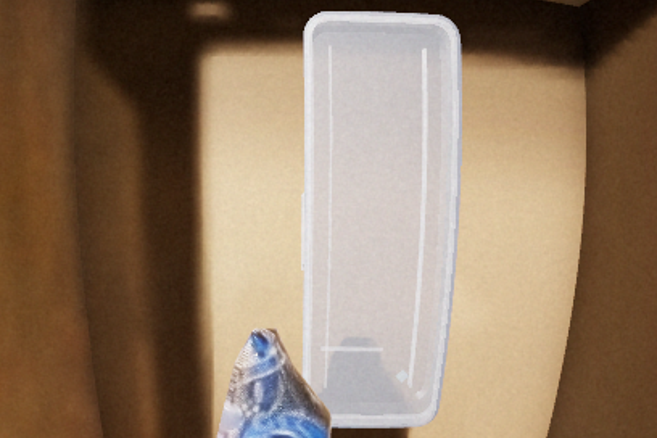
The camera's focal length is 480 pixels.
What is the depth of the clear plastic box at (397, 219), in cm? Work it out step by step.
Real size ~ 5.0 cm
Edge pixels: (301, 218), (458, 221)
Size in the image = sqrt((458 - 301)**2 + (221 - 218)**2) = 157 px
Distance from the camera = focal length * real size / size in the image = 480 * 5.0 / 157 = 15.3 cm
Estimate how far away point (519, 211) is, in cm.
16.4
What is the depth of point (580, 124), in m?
0.155
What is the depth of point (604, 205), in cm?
14.5
